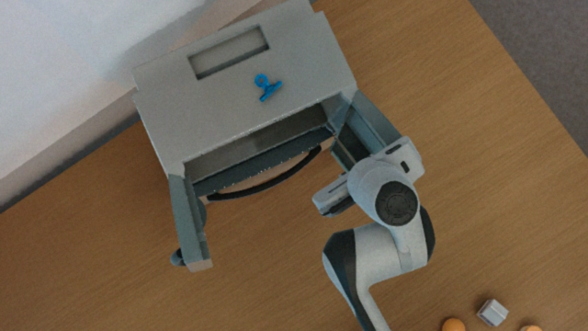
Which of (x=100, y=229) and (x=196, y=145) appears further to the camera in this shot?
(x=100, y=229)

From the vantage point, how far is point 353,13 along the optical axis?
2839 millimetres

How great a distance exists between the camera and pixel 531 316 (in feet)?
9.058

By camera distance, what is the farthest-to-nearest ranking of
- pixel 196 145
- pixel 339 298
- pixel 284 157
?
pixel 339 298
pixel 284 157
pixel 196 145

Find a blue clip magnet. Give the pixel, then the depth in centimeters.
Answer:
(268, 87), 220.9 centimeters

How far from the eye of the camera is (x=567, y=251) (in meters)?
2.786

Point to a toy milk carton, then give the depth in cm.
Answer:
(496, 311), 266.0 cm

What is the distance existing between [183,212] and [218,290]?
1.937 feet

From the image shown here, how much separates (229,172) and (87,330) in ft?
1.620

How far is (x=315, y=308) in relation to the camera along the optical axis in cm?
274.0

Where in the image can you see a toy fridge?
[206, 155]

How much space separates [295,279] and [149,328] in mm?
342

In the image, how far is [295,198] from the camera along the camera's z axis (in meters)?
2.773

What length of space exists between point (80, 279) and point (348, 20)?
0.847 meters

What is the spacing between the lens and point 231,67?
221.9cm

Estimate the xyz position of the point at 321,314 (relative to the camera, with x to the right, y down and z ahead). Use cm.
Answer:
(6.1, 33.3, 273.9)

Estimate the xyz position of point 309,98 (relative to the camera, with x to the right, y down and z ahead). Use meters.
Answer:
(0.027, -0.120, 2.219)

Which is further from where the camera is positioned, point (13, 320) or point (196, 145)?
point (13, 320)

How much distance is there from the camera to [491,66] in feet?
9.310

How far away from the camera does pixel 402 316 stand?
2.747 meters
